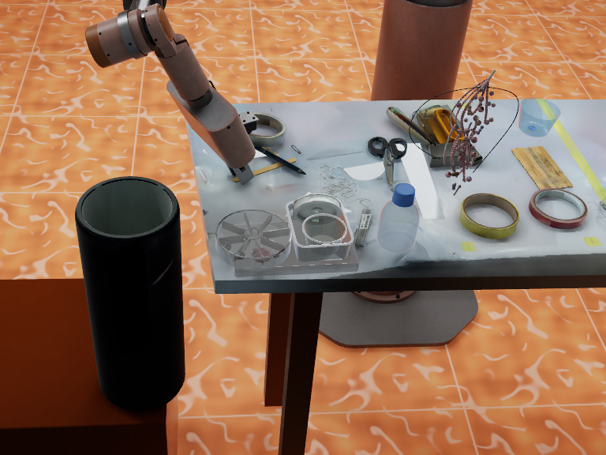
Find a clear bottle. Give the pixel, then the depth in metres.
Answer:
(397, 224), 1.113 metres

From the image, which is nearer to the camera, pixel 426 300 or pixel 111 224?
pixel 111 224

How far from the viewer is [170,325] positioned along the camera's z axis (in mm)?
1221

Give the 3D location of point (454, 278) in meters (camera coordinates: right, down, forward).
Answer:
(0.205, 0.069, 1.120)

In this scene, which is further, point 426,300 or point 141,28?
point 426,300

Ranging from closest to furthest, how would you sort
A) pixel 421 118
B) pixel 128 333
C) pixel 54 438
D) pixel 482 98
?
1. pixel 482 98
2. pixel 128 333
3. pixel 54 438
4. pixel 421 118

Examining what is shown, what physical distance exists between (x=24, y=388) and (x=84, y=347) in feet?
0.392

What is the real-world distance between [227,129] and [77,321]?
559mm

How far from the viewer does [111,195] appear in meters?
1.183

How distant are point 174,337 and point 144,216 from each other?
0.189 metres

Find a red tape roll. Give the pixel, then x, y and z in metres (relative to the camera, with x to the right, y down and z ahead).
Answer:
[583,214], at (0.415, -0.019, 1.222)

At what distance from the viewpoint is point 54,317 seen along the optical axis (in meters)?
1.455

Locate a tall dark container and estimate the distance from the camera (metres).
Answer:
(136, 370), 1.244 metres

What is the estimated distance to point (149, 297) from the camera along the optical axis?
115.6 centimetres

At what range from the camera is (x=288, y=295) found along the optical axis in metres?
1.622

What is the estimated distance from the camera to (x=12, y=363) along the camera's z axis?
137.1cm

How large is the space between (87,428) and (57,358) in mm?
153

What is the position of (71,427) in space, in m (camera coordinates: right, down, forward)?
(-0.361, 0.311, 1.287)

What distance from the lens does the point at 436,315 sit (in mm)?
2070

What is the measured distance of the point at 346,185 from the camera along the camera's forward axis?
49.30 inches
